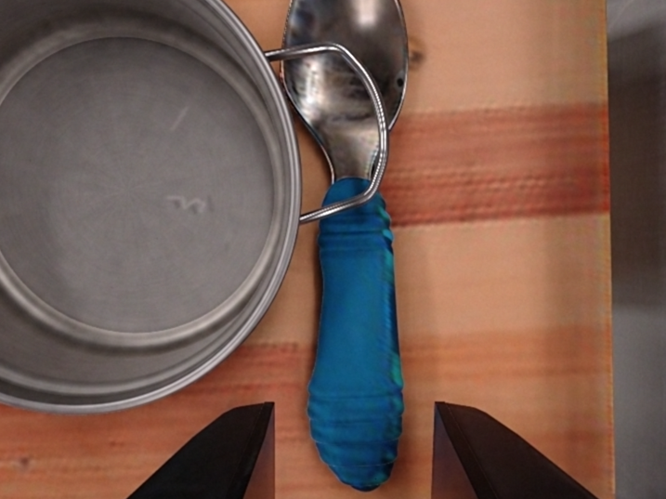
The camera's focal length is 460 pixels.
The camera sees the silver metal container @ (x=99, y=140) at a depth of 13 cm.
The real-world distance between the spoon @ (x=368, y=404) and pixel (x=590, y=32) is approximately 11 cm.
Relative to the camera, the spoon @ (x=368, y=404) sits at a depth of 12 cm.
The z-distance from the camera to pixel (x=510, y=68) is 12 cm.
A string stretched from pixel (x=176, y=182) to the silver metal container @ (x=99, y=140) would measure 2 cm.
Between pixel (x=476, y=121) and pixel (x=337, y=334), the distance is 7 cm.
